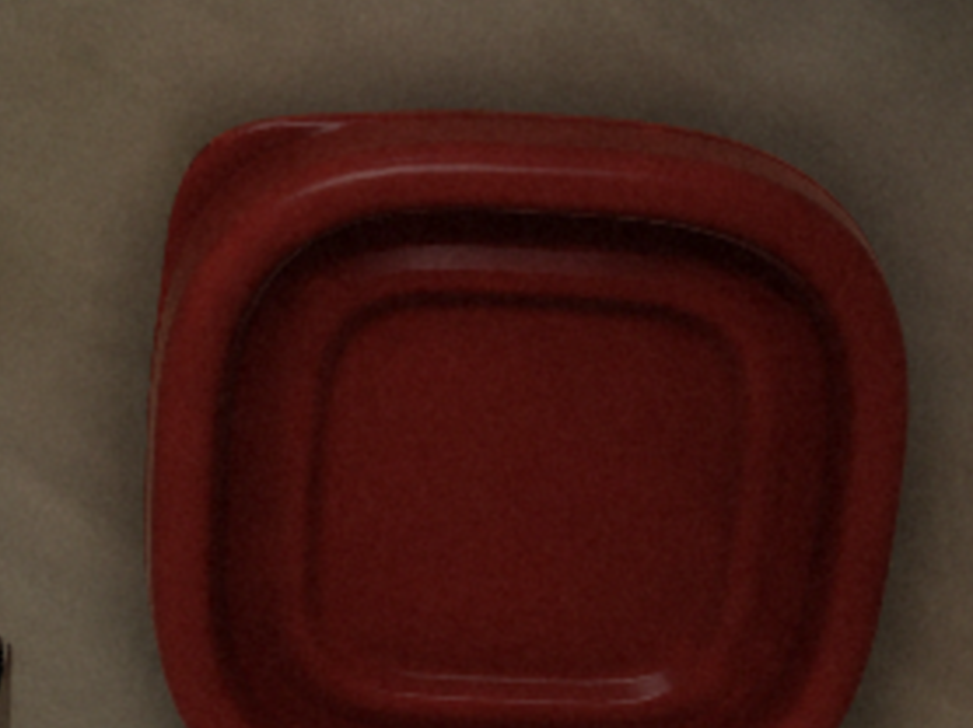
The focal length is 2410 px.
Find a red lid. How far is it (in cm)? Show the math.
Position in the image: (418, 523)
Edge pixels: (147, 458), (899, 498)
Size in the image = sqrt((899 - 147)**2 + (498 - 458)**2) = 753 px
Actual size ~ 6.6 cm
Depth = focal length * actual size / size in the image = 2410 * 6.6 / 753 = 21.1 cm
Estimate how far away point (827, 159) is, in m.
0.213
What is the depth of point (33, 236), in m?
0.214
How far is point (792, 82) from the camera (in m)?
0.210
